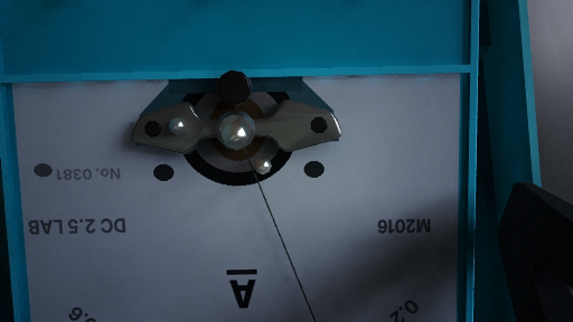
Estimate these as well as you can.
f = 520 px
the spot at <147, 26> distance to camera:
0.101 meters.
the spot at <242, 15> distance from lens:
0.101 meters.
camera-to-spot at <376, 266> distance:
0.106 meters.
